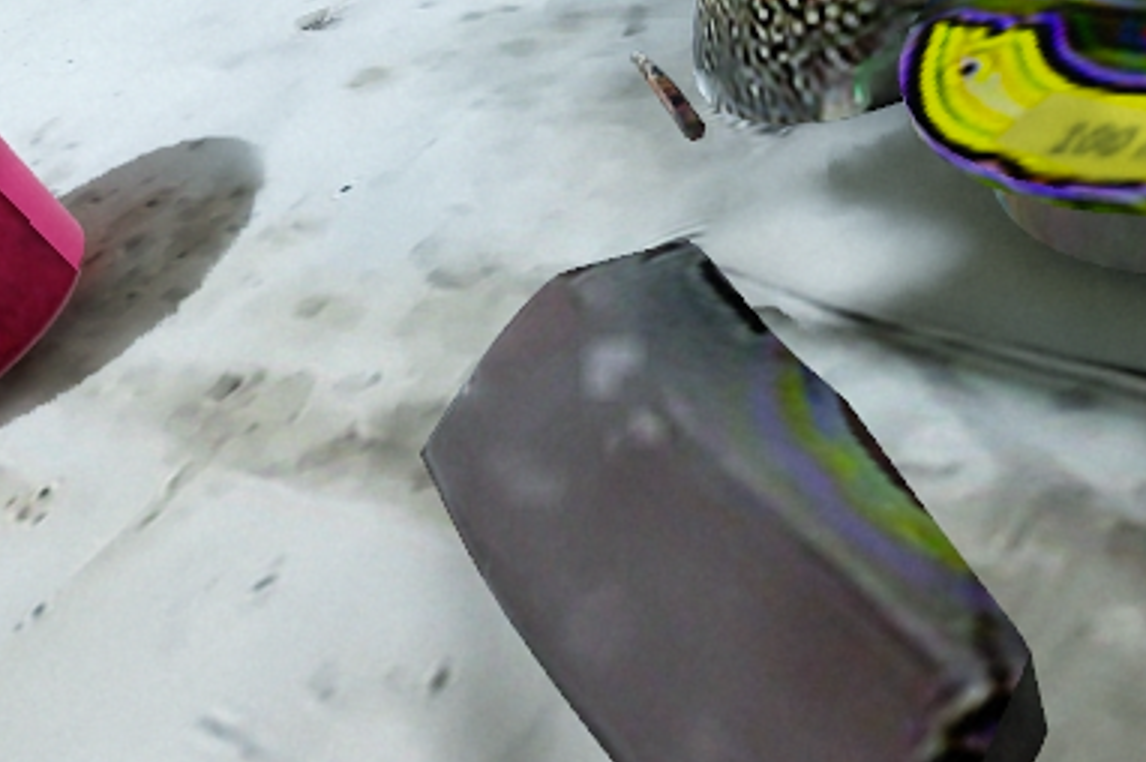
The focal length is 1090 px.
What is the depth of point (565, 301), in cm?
17.1
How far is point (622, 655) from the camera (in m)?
0.13
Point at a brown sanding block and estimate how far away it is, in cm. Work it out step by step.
Location: (820, 586)
Edges: (591, 733), (913, 492)
Size in the image = √((913 − 591)² + (733 − 492)²) = 402 px
Real size ≈ 4.7 cm
Distance = focal length × real size ÷ size in the image = 1090 × 4.7 ÷ 402 = 12.7 cm
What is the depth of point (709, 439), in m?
0.14
